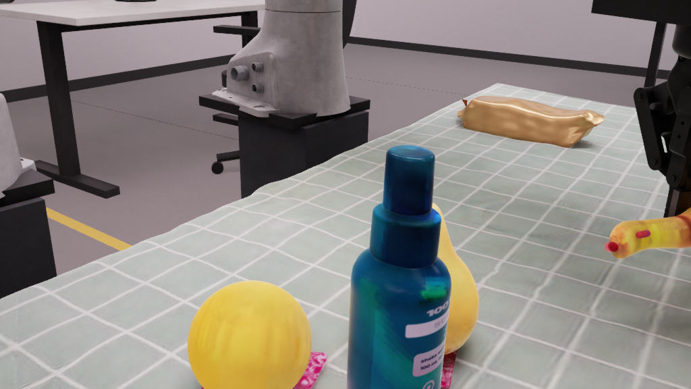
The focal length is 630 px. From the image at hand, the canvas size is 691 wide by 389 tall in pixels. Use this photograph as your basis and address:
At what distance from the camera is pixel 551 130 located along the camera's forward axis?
2.573 feet

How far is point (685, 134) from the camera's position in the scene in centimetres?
40.3

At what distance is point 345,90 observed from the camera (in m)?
0.92

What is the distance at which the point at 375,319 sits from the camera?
0.24m

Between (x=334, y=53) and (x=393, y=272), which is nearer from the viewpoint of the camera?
(x=393, y=272)

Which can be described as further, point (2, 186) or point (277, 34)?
point (277, 34)

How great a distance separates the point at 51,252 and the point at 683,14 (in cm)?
56.8

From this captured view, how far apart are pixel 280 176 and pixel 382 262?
68.3 centimetres

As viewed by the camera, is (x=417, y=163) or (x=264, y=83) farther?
(x=264, y=83)

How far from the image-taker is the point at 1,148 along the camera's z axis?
58.5 centimetres

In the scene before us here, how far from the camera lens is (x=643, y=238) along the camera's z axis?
40.3 cm

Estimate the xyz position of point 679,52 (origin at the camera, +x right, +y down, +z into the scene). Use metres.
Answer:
(0.203, -0.086, 0.380)

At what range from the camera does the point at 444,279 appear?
0.24 m

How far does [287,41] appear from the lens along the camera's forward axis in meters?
0.86

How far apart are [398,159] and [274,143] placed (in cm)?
68.9

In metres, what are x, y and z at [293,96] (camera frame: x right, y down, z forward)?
(-0.072, -0.136, 0.872)

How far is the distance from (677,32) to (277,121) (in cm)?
56.6
